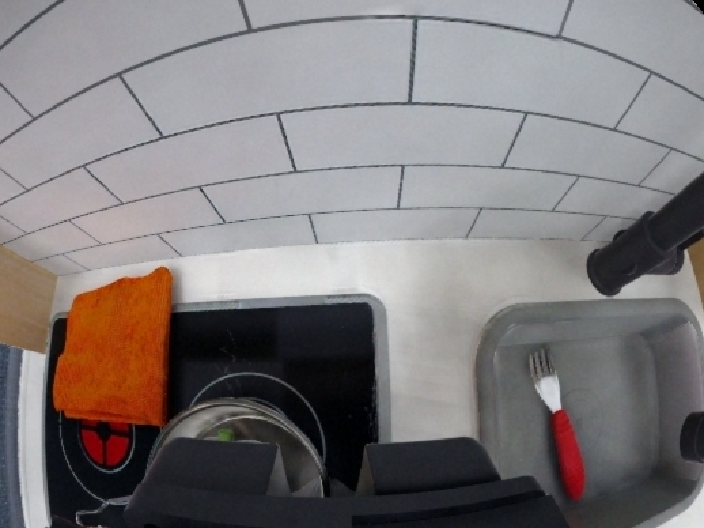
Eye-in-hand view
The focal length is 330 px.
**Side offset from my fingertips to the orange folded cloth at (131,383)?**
Left by 12.7 cm

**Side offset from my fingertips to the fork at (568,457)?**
Right by 19.5 cm

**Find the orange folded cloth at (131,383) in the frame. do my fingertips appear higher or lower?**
Lower

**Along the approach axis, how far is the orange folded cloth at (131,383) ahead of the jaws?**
5.5 cm

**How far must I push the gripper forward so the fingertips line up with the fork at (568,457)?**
3.8 cm

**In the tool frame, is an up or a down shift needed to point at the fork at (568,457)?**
Down

